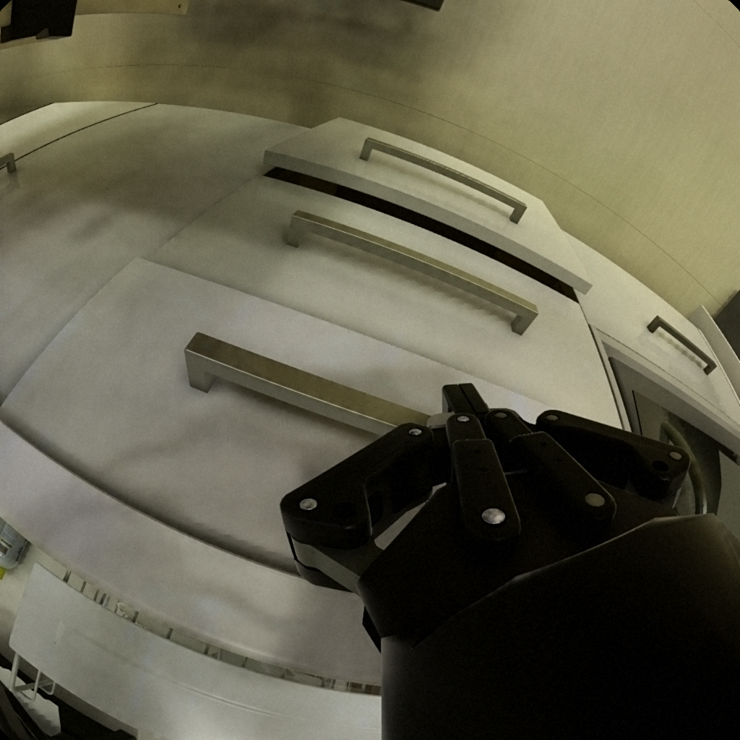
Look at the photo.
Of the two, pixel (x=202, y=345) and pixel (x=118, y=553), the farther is pixel (x=202, y=345).
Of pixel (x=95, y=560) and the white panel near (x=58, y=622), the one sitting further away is the white panel near (x=58, y=622).
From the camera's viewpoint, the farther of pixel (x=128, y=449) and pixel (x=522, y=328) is pixel (x=522, y=328).
